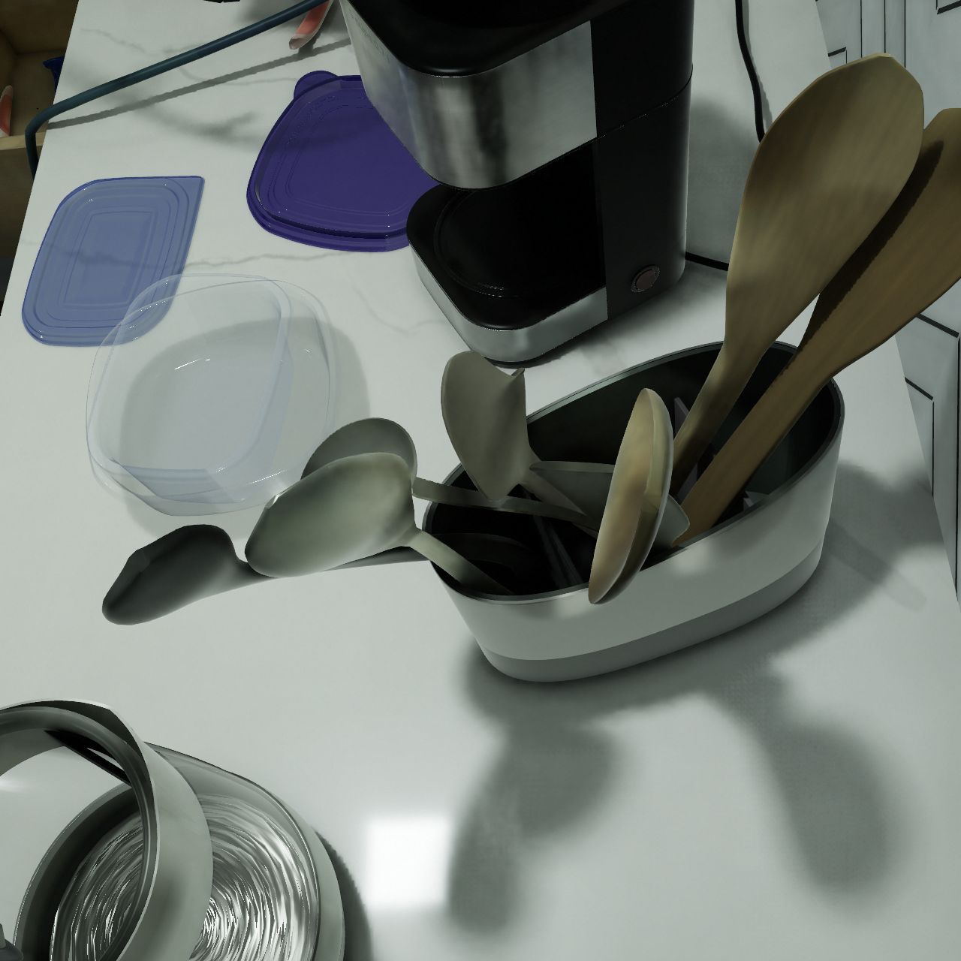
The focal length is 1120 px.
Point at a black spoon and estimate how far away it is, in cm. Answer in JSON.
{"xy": [177, 559], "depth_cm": 34.7}
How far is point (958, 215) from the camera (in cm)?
45.7
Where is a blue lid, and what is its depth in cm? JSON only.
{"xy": [107, 256], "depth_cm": 84.9}
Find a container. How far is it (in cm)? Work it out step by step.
Position in the image: (159, 431)
Edges: (106, 360), (287, 405)
Size in pixels = √((287 − 106)² + (405 − 360)²) = 187 px
Real size ≈ 11.6 cm
Distance from the camera = focal length × real size / size in pixels = 1120 × 11.6 / 187 = 69.5 cm
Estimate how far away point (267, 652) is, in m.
0.675
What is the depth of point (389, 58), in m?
0.560
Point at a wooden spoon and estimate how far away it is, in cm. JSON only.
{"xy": [808, 158], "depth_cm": 46.1}
